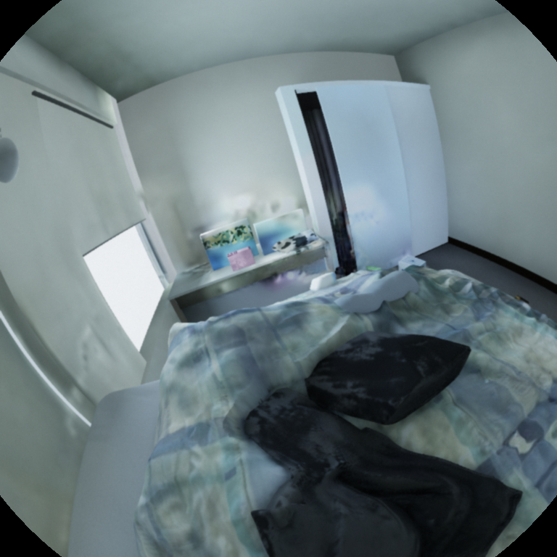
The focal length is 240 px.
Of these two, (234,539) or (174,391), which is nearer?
(234,539)

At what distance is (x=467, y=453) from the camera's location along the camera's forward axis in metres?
0.24

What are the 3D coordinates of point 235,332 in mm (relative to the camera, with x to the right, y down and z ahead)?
(-97, 121, 531)

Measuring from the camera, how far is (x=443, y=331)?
46.2cm

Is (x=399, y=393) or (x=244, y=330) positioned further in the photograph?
(x=244, y=330)

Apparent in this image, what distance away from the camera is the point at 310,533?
0.14 meters

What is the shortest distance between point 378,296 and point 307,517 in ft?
1.64

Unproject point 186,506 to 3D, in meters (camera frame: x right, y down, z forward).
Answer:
(-0.132, 0.326, 0.220)

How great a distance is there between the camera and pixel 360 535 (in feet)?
0.46

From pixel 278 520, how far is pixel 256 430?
214 millimetres

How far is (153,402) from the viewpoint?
22.68 inches

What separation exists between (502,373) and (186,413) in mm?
631

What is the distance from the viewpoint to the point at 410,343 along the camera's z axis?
374 mm

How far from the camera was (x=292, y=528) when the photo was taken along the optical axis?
0.14m

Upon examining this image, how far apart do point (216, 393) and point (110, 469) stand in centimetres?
40.0

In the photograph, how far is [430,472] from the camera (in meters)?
0.22

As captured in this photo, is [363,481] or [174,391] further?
[174,391]
